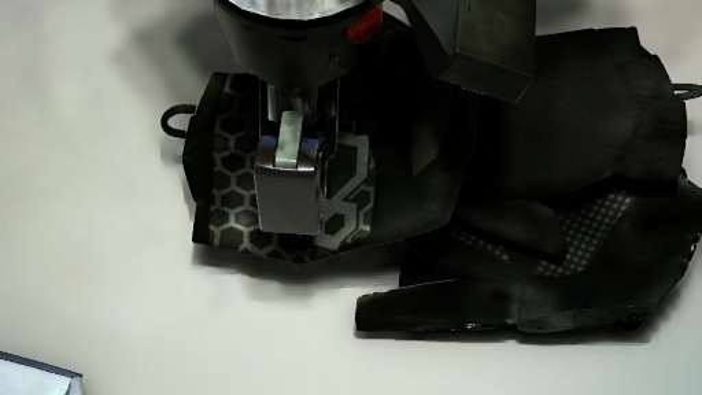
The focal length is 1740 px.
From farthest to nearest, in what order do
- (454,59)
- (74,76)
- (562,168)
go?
(74,76) > (562,168) > (454,59)

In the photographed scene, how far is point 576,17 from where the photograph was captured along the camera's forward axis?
0.963 metres

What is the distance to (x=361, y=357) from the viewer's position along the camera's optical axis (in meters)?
0.852

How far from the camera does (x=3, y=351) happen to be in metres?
0.853

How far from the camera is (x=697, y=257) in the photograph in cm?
88.2

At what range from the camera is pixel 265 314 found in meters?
0.864

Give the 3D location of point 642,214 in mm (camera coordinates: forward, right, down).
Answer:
(858, 144, 8)

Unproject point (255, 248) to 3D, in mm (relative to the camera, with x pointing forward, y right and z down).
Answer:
(841, -46, 25)

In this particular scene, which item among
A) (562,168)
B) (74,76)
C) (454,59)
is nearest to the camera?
(454,59)

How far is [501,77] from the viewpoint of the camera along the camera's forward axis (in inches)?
27.30

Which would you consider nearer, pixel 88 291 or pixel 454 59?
pixel 454 59

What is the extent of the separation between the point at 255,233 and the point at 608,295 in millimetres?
172

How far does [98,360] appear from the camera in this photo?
0.851m

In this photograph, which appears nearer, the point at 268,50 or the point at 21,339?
the point at 268,50

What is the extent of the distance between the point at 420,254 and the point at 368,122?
0.229 feet

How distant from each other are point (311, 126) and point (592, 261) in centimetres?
15.6

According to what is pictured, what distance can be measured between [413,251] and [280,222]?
0.115 metres

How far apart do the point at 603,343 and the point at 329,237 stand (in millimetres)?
146

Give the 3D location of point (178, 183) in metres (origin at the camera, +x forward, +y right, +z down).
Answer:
(0.905, -0.090, -0.007)

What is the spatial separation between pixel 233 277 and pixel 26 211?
115 mm

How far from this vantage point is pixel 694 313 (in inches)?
34.04

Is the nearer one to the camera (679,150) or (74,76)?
(679,150)

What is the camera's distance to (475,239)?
33.78 inches
